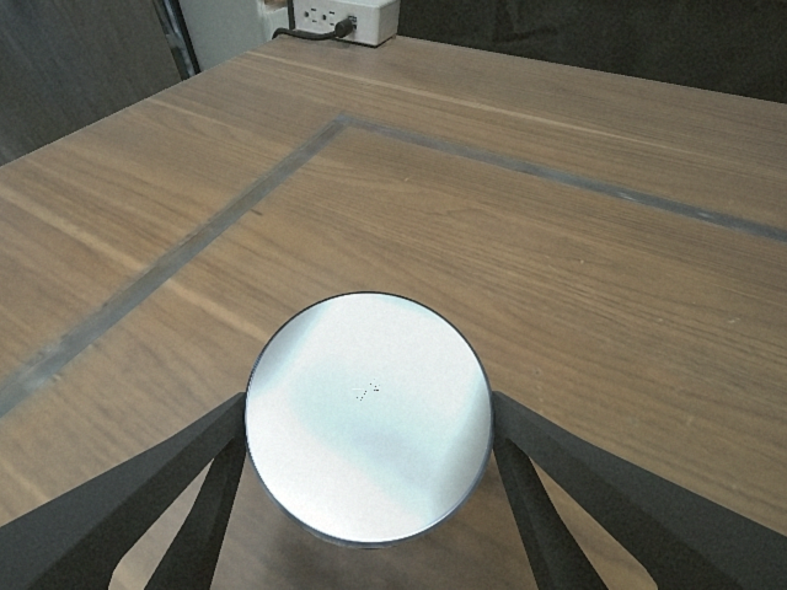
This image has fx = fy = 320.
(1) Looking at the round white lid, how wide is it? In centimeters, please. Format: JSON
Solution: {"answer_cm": 8.0}
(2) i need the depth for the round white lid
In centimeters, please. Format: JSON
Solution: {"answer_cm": 10.6}
